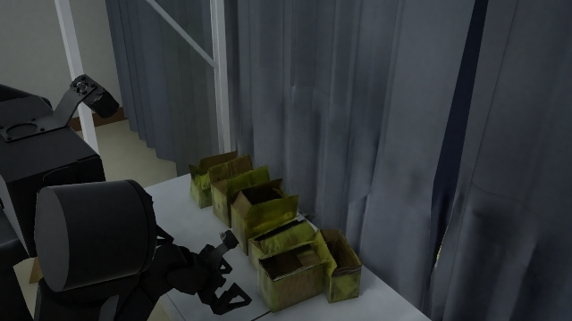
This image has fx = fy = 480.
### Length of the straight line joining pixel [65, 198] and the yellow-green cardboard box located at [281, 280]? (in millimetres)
Roughly 694mm.

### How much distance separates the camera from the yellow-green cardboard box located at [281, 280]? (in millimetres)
Roughly 1132mm.

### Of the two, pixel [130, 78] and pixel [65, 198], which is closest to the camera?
Pixel [65, 198].

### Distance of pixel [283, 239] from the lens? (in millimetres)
Roughly 1261mm.

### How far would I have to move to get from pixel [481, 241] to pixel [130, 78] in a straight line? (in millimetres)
Roughly 2277mm.

